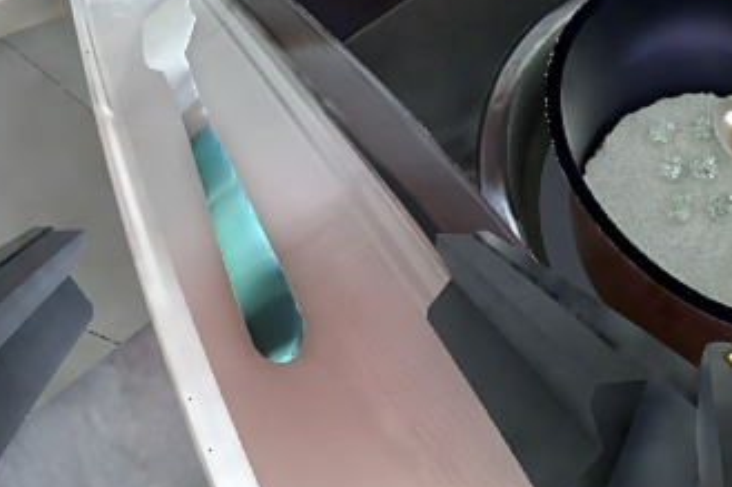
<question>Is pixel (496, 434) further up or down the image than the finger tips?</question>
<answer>down</answer>
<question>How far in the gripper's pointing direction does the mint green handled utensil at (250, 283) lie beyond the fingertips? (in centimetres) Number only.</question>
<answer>6.0</answer>
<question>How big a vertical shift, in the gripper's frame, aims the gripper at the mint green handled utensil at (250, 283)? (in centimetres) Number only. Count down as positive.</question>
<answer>+2.8</answer>
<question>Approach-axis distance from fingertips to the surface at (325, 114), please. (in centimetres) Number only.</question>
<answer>9.9</answer>
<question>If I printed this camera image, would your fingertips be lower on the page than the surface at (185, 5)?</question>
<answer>yes</answer>
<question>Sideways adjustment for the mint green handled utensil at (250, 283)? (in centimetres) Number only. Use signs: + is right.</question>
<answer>-0.5</answer>
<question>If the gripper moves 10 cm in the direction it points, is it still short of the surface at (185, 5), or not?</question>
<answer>yes</answer>
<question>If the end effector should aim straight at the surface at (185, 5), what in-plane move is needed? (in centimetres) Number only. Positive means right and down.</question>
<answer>[-4.6, -9.2]</answer>
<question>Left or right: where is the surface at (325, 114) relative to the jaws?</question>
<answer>right</answer>
